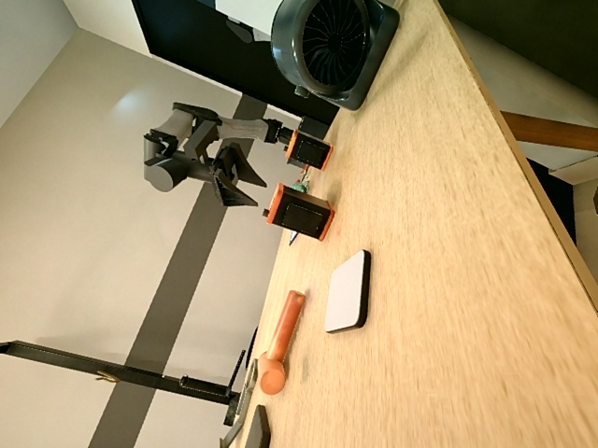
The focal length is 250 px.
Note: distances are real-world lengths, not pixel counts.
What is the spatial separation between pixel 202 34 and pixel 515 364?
2.386 meters

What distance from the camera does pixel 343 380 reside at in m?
0.202

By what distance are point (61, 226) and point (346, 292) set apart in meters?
2.223

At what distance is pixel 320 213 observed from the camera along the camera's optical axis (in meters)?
0.368

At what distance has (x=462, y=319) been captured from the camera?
0.120 metres

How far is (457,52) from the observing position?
20.3 cm

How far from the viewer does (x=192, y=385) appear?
1438 millimetres

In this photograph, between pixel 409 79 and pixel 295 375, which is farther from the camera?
pixel 295 375

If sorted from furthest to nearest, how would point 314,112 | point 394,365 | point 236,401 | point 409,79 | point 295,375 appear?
point 314,112 > point 236,401 > point 295,375 > point 409,79 > point 394,365

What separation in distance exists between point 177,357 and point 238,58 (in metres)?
2.235

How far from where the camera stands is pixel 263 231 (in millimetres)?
2050

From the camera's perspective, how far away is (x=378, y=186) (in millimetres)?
260

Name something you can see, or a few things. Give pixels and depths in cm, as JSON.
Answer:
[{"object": "dark grey fan", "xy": [332, 56], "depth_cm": 39.7}, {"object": "flat rounded slab", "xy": [351, 279], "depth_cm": 22.9}]

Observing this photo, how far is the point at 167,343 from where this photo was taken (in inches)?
66.94

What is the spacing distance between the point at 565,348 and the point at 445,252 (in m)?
0.067

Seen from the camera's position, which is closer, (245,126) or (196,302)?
(245,126)

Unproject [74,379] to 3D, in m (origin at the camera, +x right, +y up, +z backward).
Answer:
(-1.384, -0.958, -1.533)

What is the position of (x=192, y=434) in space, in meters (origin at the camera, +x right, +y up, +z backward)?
(-0.695, -1.369, -1.618)
